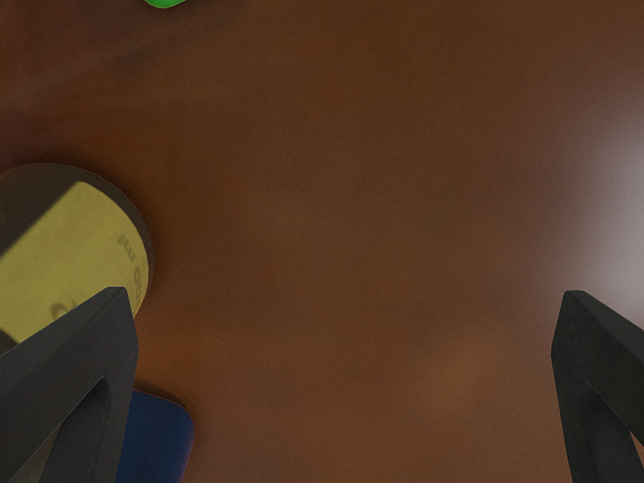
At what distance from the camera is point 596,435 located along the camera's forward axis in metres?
0.102

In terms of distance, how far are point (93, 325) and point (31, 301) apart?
0.329ft

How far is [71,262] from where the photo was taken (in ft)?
0.698

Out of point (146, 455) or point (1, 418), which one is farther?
point (146, 455)

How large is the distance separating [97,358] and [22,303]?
0.317 feet

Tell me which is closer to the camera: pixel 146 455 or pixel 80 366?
pixel 80 366

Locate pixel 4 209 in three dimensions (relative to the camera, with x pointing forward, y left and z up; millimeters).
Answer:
(219, 97, 10)

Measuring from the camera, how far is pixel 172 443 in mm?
286

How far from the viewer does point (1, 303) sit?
18.1 centimetres

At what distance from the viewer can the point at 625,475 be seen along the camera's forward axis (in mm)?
99

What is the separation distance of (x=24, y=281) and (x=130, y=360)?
3.55 inches

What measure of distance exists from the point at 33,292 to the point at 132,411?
114mm

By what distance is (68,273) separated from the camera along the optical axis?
20.8 cm

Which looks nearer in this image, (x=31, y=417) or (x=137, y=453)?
(x=31, y=417)

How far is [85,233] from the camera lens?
228mm

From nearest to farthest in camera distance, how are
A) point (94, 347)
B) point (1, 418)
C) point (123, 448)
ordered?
point (1, 418) → point (94, 347) → point (123, 448)

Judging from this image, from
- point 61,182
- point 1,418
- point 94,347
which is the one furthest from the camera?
point 61,182

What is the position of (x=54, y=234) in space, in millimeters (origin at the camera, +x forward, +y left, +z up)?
(217, 81, 2)

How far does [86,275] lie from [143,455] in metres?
0.092

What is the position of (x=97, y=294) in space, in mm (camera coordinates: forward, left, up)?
(109, 34, -8)

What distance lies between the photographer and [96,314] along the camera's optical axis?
10.1 cm

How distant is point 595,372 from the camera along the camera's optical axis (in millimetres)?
98
